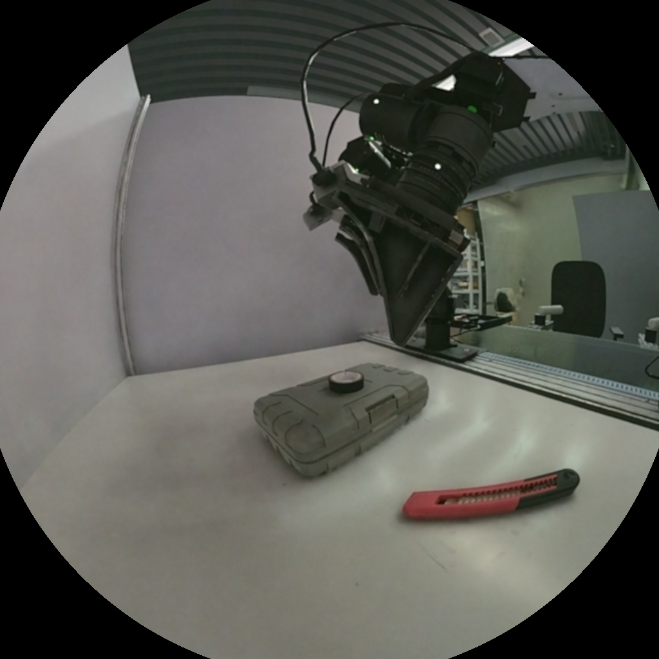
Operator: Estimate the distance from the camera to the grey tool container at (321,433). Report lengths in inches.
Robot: 7.5
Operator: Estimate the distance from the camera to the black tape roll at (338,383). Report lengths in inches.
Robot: 10.2
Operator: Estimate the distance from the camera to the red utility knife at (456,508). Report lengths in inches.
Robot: 4.7
